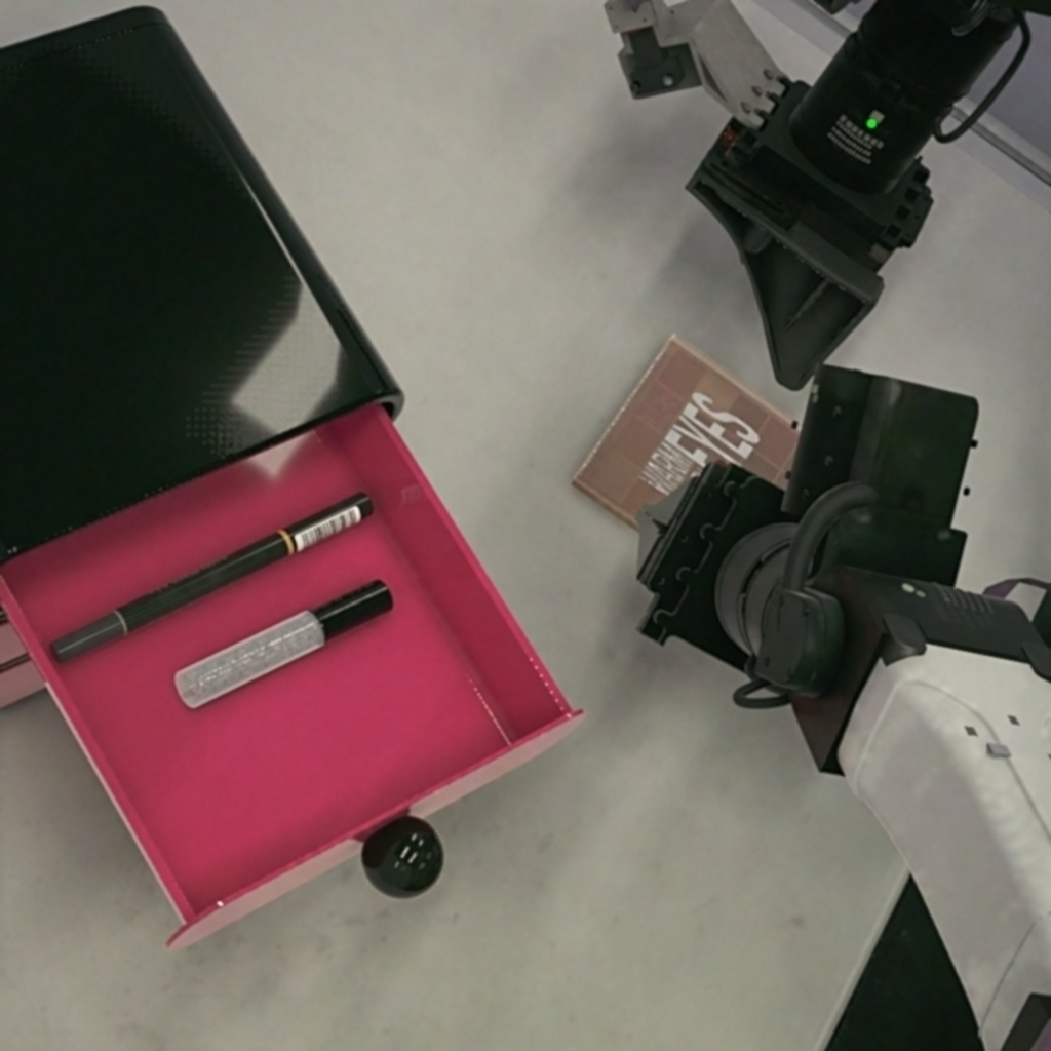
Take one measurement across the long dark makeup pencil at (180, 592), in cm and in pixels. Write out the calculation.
Actual size ~ 14.3 cm
Edges: (51, 655), (371, 500)
Apparent size = sqrt((371 - 51)**2 + (655 - 500)**2) = 356 px
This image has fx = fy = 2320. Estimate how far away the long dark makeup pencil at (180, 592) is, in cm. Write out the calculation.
Distance from the camera = focal length * actual size / apparent size = 2320 * 14.3 / 356 = 93.2 cm
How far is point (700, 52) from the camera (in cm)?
104.4
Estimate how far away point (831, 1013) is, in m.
1.052
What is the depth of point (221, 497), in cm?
91.1
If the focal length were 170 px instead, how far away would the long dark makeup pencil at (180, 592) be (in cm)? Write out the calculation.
Distance from the camera = focal length * actual size / apparent size = 170 * 14.3 / 356 = 6.8 cm
